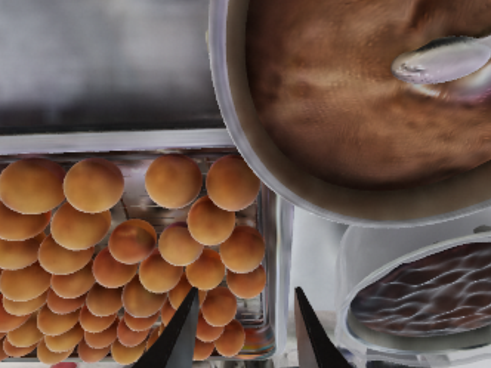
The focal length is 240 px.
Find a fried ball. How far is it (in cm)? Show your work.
Pixel: (138, 246)
Endpoints: (117, 226), (147, 256)
Apparent span = √((147 - 117)² + (256 - 226)²) = 42 px
True span ≈ 3.5 cm
Depth = focal length × true span / apparent span = 240 × 3.5 / 42 = 20.0 cm
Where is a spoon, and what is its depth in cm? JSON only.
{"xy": [447, 65], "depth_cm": 10.4}
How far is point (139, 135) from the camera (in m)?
0.145
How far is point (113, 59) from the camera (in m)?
0.162
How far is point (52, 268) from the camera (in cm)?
19.2
